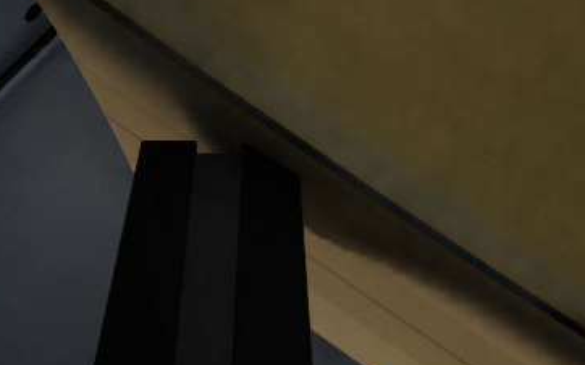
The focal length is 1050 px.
range to point (8, 317) (inches) = 9.4
point (267, 234) camera distance (inches) = 4.5
camera proximity point (311, 228) vs point (201, 288) = point (201, 288)
point (259, 349) distance from viewpoint (inches) = 4.1
point (535, 75) z distance from camera (inches) = 4.3
